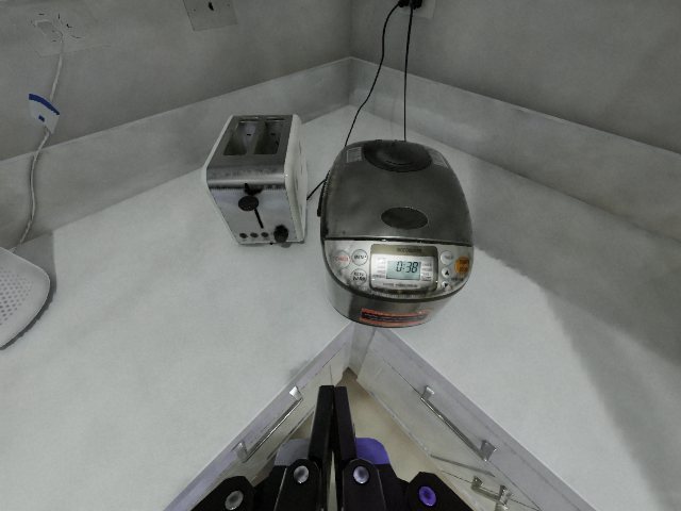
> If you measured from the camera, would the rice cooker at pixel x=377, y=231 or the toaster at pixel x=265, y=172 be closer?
the rice cooker
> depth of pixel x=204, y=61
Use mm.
589 mm
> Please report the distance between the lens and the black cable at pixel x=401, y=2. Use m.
0.642 m
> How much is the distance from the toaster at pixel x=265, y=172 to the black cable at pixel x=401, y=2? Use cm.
68.3 cm
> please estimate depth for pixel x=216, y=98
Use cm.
64.0 cm
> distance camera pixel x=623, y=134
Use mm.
527 mm
